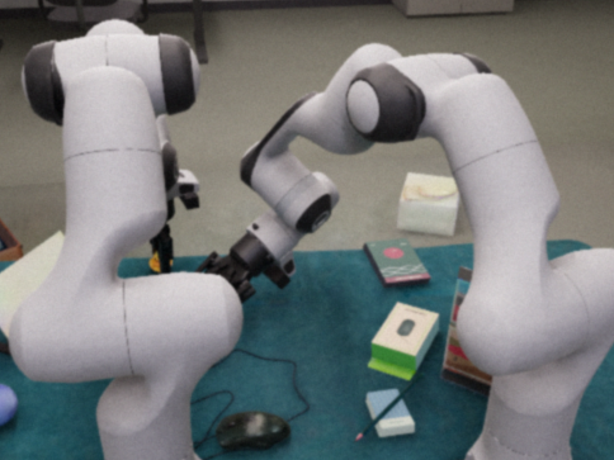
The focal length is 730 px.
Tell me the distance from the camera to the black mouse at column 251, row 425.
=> 112.4 centimetres.
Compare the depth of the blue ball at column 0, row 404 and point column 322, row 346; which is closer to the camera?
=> The blue ball at column 0, row 404.
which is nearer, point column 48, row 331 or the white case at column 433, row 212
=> Point column 48, row 331.
